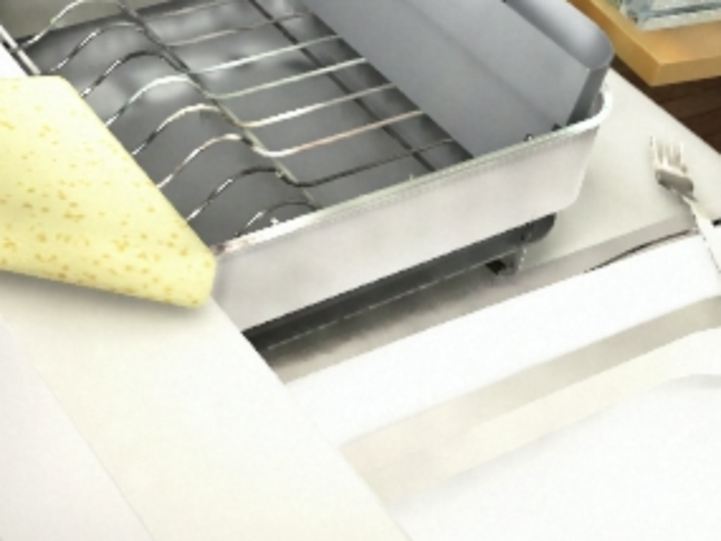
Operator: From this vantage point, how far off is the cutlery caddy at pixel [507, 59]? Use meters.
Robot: 0.902 metres
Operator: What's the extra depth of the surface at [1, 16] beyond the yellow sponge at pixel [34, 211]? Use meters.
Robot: 0.569 metres
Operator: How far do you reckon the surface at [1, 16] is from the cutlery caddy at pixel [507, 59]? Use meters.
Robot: 0.370 metres
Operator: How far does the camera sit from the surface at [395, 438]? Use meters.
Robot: 0.832 metres
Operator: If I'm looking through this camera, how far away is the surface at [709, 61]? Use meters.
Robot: 1.502 metres
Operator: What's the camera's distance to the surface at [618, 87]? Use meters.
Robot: 1.161 metres
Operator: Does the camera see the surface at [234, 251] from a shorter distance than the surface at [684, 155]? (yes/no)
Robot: yes
